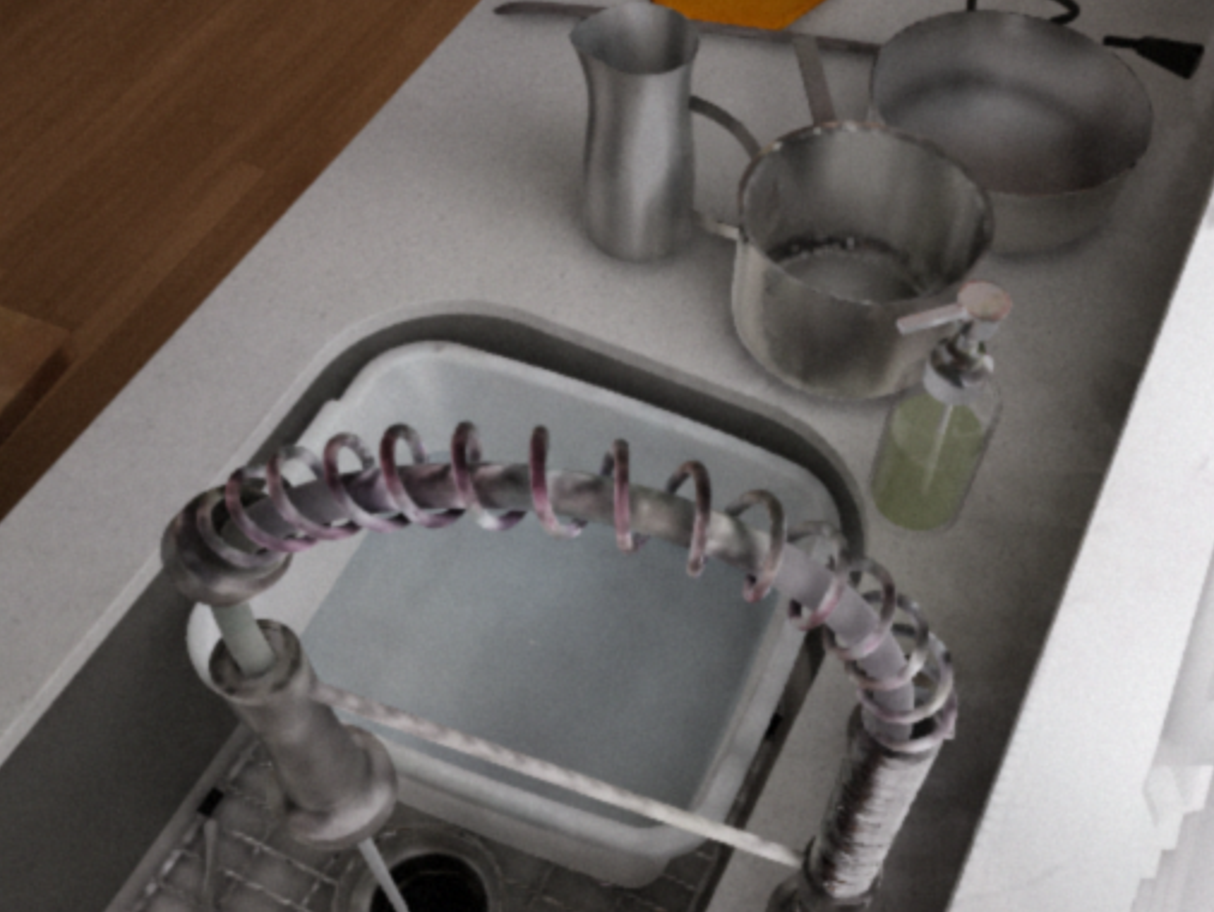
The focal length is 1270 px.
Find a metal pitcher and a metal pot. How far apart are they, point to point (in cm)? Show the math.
Metal pitcher: at (653, 140), depth ≈ 85.3 cm
Metal pot: at (927, 224), depth ≈ 91.6 cm
Offset in the image plane ≈ 19.9 cm
Depth offset = 91.6 − 85.3 = 6.3 cm
Distance = √(offset in the image plane² + depth offset²) = √(19.9² + 6.3²) = 20.9 cm
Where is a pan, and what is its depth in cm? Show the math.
Pixel: (968, 78)
Edges: (904, 28), (1134, 170)
Size in the image = √((1134 − 904)² + (170 − 28)²) = 270 px
Physical size ≈ 21.4 cm
Distance = focal length × physical size ÷ size in the image = 1270 × 21.4 ÷ 270 = 100.7 cm
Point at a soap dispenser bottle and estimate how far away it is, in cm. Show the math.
Pixel: (927, 433)
Edges: (881, 436), (978, 468)
Size in the image = √((978 − 881)² + (468 − 436)²) = 102 px
Physical size ≈ 6.2 cm
Distance = focal length × physical size ÷ size in the image = 1270 × 6.2 ÷ 102 = 77.2 cm
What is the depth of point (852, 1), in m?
1.127
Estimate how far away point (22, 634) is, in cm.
75.7
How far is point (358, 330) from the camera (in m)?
0.902
